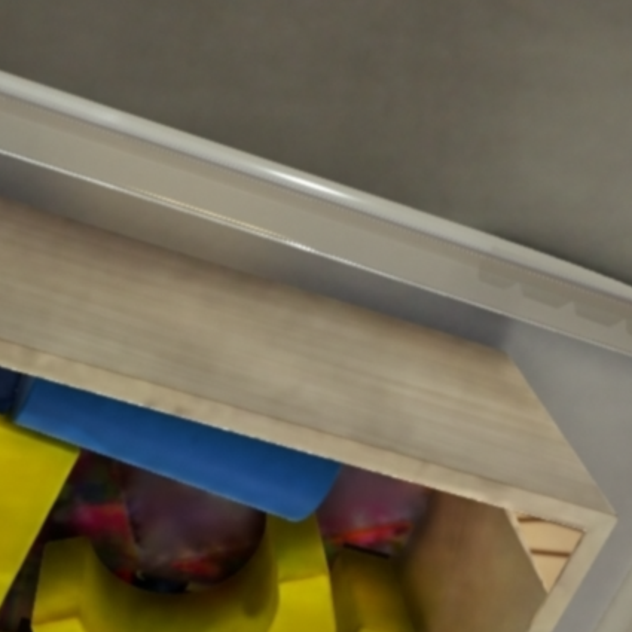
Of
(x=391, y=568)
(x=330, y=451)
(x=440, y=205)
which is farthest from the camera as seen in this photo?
(x=391, y=568)

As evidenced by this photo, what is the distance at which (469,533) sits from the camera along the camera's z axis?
0.770ft

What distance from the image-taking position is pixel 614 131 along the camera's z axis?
9.45 inches

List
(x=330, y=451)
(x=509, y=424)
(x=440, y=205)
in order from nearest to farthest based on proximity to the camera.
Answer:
1. (x=330, y=451)
2. (x=509, y=424)
3. (x=440, y=205)

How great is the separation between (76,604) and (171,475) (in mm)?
35

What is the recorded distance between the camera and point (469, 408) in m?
0.21

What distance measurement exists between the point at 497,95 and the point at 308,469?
8.6cm

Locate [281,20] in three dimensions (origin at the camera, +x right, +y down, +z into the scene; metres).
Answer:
(-0.007, -0.058, 0.220)

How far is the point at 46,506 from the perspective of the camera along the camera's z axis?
0.22 metres

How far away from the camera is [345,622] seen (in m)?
0.25

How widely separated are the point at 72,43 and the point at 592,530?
132 mm

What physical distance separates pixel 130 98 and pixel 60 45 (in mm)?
17

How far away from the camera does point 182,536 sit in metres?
0.25

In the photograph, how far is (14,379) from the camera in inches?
8.49

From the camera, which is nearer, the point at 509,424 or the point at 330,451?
the point at 330,451

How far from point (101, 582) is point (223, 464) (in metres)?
0.05

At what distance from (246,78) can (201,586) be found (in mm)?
115

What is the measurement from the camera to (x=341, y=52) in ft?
0.74

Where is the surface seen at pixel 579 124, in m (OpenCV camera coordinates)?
(0.054, -0.040, 0.238)

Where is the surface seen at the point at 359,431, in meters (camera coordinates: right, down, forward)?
(0.007, 0.019, 0.185)

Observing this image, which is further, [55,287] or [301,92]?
[301,92]

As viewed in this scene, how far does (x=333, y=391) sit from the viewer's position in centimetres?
19.6
